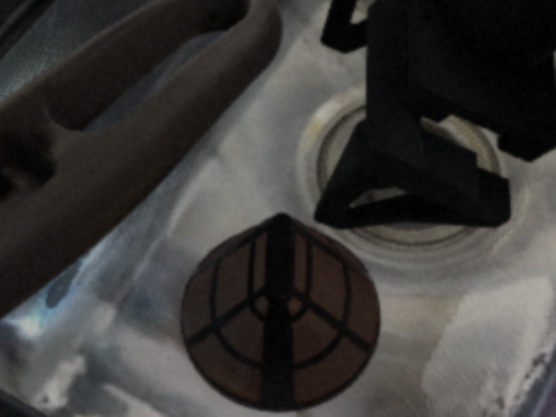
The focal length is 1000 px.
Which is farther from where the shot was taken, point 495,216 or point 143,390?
point 143,390

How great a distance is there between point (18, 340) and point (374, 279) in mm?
217

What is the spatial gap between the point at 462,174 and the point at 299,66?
371 millimetres

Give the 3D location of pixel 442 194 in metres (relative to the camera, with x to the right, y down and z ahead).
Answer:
(0.057, -0.005, 0.347)

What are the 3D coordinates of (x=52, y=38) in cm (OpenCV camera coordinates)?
(-11.9, -9.0, 53.8)

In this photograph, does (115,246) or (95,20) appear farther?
(115,246)

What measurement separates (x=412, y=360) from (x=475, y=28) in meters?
0.30

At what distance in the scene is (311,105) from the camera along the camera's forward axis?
69.2 cm

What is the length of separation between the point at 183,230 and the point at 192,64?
0.47 metres

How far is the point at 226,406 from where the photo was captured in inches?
22.81

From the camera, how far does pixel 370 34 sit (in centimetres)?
35.8

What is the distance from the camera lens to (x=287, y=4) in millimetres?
729

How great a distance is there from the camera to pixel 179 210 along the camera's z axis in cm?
64.6

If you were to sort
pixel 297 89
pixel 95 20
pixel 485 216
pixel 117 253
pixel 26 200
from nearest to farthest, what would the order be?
pixel 26 200, pixel 485 216, pixel 95 20, pixel 117 253, pixel 297 89

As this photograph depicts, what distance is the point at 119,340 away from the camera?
1.970 feet

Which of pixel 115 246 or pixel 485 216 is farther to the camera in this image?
pixel 115 246

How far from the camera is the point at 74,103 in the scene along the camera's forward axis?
0.18 meters

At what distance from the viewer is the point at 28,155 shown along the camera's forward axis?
0.17 meters

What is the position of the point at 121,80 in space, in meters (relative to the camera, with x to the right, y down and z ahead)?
(-0.029, -0.024, 0.191)

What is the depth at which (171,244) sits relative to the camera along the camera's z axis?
63.4 centimetres

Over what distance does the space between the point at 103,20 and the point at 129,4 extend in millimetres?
25

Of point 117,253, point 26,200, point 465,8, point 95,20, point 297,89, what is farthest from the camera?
point 297,89

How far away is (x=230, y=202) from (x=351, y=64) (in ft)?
0.46
